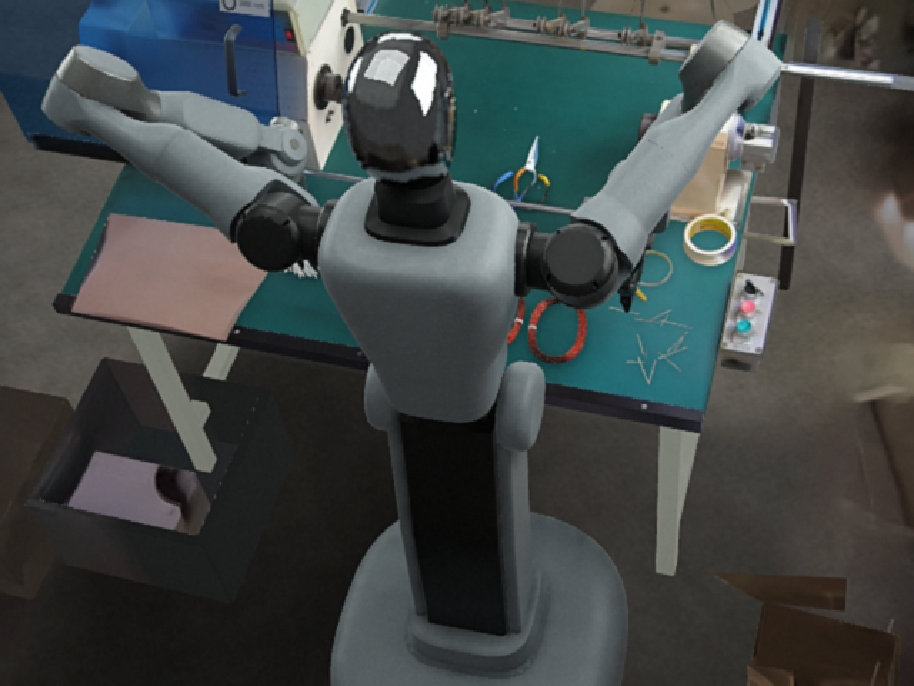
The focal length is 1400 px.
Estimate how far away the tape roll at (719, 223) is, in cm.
255.8
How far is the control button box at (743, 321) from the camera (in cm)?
241.8
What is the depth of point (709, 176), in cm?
256.4
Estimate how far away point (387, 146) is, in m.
1.668
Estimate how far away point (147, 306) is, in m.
2.657
